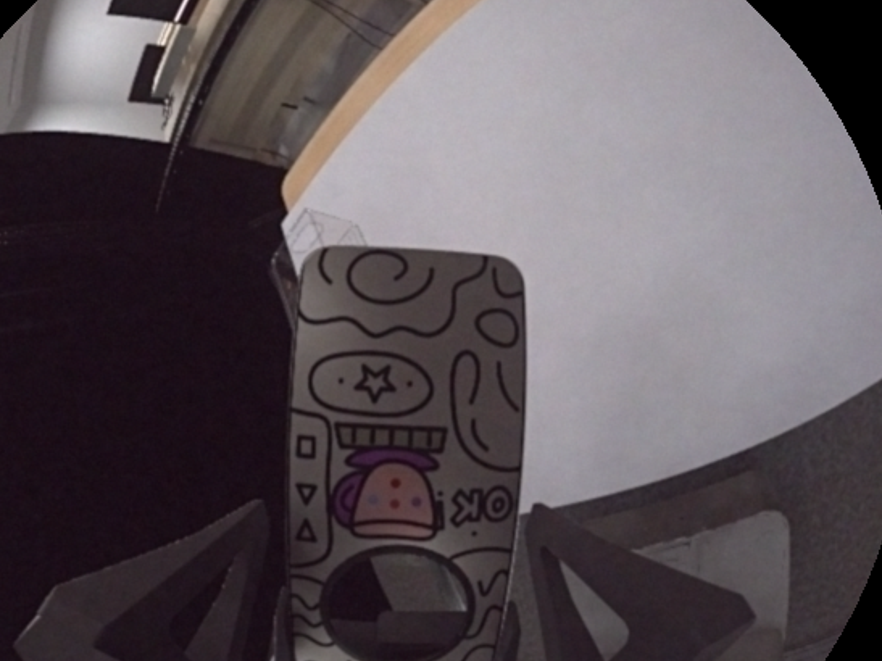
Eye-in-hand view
1. How far ahead, along the approach direction, is the rounded rectangular slab at pixel (x=373, y=337) from the gripper fingers? Roughly is fine. Use a full sentence.
The approach depth from the fingertips to the rounded rectangular slab at pixel (x=373, y=337) is about 1 in.
2. Is point (x=391, y=347) less than 3.9 in from where the fingers end?
yes
3. From the camera, how far is point (x=531, y=31)? Roughly is fine. Use a full sentence.
From the viewpoint of this photo, point (x=531, y=31) is 8 in away.
4. I need to center on point (x=624, y=442). Shift left or right? Use a full sentence.
Relative to the gripper, point (x=624, y=442) is on the right.
5. For the fingers to point straight at the rounded rectangular slab at pixel (x=373, y=337), how much horizontal and vertical travel is needed? Roughly is fine. Use a full sentence.
The alignment correction needed for the rounded rectangular slab at pixel (x=373, y=337) in the gripper's own frame is 0 in left and 2 in up.
